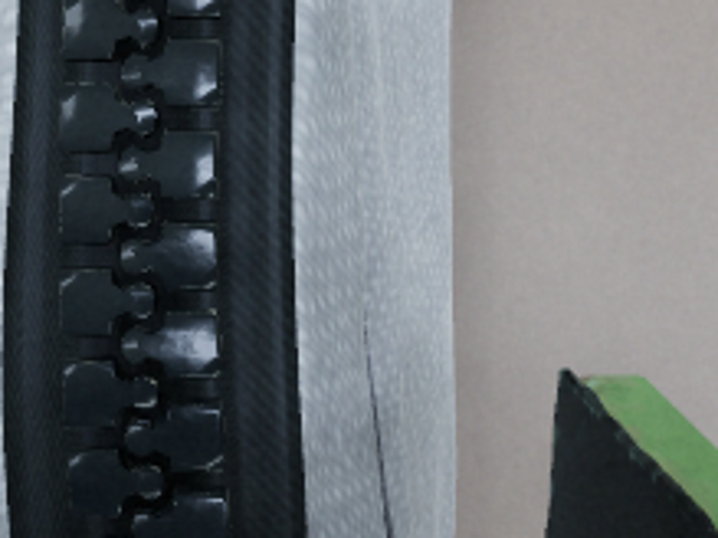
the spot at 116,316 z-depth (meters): 0.113
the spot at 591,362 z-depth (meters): 0.215
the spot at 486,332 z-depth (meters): 0.212
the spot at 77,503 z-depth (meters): 0.114
